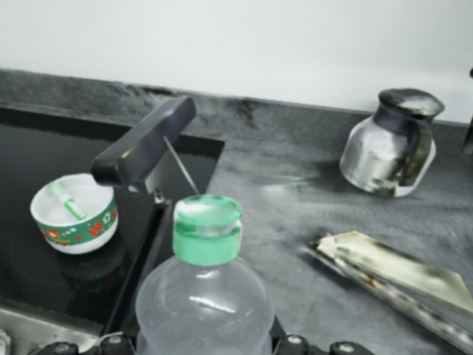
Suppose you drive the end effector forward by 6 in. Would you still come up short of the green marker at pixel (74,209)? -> Yes
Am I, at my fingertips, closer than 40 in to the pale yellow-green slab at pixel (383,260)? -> Yes
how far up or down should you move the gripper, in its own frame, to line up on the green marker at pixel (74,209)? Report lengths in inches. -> Up: 1.6 in
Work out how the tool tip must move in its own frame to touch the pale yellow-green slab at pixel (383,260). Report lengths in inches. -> Right: 11.2 in; down: 1.7 in; forward: 12.6 in
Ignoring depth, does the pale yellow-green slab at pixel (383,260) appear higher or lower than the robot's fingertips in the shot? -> Higher
